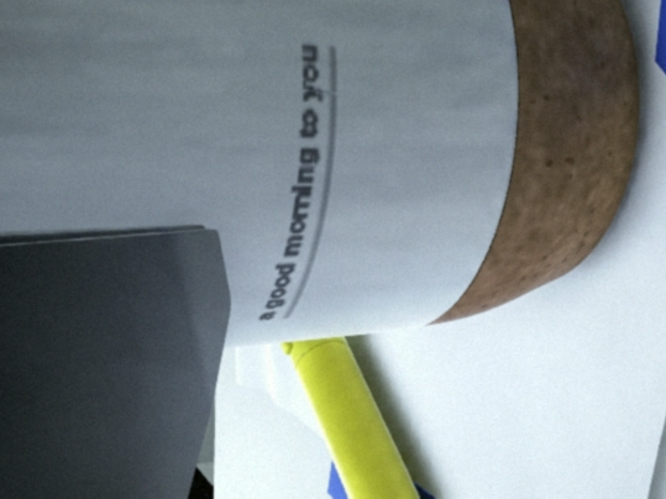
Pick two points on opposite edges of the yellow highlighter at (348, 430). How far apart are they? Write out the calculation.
True size: about 1.6 cm
Opposite edges: (325, 442), (381, 416)
Size in the image = sqrt((381 - 325)^2 + (442 - 416)^2) = 62 px
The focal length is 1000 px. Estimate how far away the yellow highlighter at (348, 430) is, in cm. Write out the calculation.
Distance from the camera = focal length * true size / size in the image = 1000 * 1.6 / 62 = 25.8 cm
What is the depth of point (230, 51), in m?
0.14
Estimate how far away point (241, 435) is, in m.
0.38
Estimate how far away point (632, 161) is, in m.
0.18
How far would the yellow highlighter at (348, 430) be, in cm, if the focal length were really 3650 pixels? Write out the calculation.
Distance from the camera = focal length * true size / size in the image = 3650 * 1.6 / 62 = 94.2 cm
